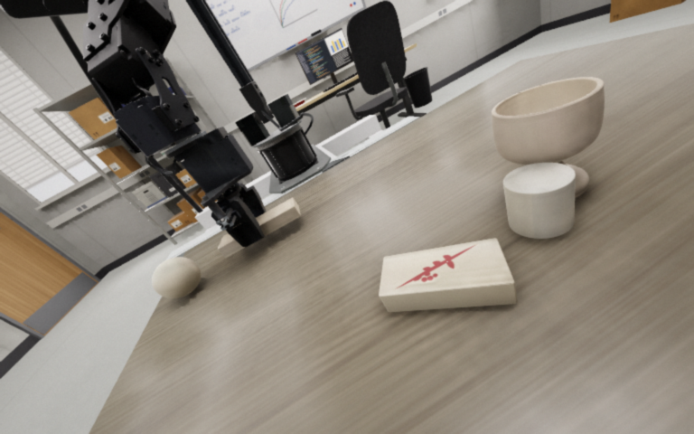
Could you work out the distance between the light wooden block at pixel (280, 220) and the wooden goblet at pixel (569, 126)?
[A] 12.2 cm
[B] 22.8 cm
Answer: [B] 22.8 cm
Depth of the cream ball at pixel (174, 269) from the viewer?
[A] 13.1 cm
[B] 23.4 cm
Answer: [B] 23.4 cm
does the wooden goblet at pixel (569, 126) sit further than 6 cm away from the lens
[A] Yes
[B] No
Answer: [A] Yes
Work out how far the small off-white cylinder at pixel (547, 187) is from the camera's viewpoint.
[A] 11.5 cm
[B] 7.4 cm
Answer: [A] 11.5 cm
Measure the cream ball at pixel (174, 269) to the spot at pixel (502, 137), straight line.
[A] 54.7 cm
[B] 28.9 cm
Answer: [B] 28.9 cm
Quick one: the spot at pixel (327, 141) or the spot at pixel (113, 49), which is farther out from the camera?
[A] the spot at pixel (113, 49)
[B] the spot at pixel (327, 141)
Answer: [B] the spot at pixel (327, 141)
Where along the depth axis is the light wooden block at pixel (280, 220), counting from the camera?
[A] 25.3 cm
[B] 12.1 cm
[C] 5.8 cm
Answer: [A] 25.3 cm
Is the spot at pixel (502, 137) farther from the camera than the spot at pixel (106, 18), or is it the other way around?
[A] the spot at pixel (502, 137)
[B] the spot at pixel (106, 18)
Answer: [B] the spot at pixel (106, 18)
